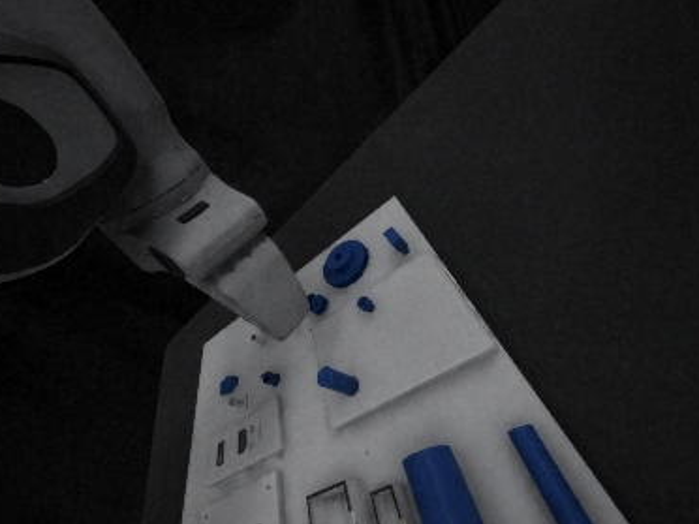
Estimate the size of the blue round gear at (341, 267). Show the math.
Physical span ~ 6.2 cm
Edges: (327, 282), (364, 245)
Span in the image = sqrt((364 - 327)**2 + (282 - 245)**2) = 52 px
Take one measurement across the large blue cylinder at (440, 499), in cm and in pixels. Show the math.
Physical span ~ 3.3 cm
Edges: (417, 509), (469, 488)
Span in the image = sqrt((469 - 417)**2 + (509 - 488)**2) = 56 px
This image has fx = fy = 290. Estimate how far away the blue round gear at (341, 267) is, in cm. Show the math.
Distance = focal length * physical span / span in the image = 290 * 6.2 / 52 = 34.6 cm
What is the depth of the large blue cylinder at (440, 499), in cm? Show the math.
Distance = focal length * physical span / span in the image = 290 * 3.3 / 56 = 17.1 cm
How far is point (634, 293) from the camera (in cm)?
18.0
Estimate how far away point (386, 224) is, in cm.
34.3
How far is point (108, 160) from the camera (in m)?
0.137
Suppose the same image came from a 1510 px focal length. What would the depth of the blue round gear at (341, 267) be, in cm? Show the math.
Distance = focal length * physical span / span in the image = 1510 * 6.2 / 52 = 180.0 cm
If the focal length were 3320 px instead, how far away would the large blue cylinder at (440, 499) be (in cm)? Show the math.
Distance = focal length * physical span / span in the image = 3320 * 3.3 / 56 = 195.6 cm
